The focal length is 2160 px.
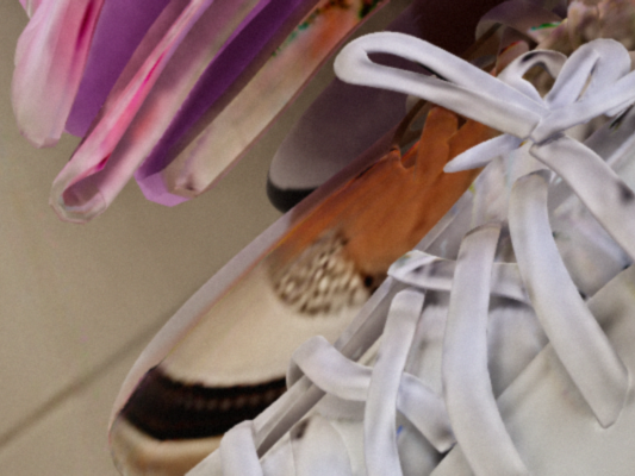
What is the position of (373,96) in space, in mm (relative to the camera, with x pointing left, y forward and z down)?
(-11, 410, -27)

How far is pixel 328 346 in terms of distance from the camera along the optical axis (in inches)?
11.54

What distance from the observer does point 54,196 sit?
31.1 centimetres

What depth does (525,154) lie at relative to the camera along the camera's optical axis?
0.30 metres

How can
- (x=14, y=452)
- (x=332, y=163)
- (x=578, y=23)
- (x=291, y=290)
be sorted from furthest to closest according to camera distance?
1. (x=14, y=452)
2. (x=332, y=163)
3. (x=291, y=290)
4. (x=578, y=23)

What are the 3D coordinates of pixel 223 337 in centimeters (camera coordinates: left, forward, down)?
(1.5, 35.3, 1.6)

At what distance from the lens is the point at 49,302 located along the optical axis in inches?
19.93

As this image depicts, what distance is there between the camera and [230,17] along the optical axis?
0.31 m

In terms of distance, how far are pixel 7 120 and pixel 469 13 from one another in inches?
5.08

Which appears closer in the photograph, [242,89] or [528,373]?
[528,373]

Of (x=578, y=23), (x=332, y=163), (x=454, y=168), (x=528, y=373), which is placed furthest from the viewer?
(x=332, y=163)

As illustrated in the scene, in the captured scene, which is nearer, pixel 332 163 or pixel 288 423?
pixel 288 423

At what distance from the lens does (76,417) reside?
1.708 feet

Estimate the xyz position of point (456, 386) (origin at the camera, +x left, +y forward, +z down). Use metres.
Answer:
(-0.017, 0.259, 0.018)

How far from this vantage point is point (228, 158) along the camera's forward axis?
0.32m

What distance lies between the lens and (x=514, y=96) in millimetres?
269

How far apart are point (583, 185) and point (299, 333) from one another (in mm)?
92

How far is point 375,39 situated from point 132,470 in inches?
4.59

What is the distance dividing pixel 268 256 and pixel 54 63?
0.07 m

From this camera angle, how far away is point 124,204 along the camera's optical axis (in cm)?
49.7

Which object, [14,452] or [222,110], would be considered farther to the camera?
[14,452]

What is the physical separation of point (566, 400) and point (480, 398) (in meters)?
0.01

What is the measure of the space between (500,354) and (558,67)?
4.8cm
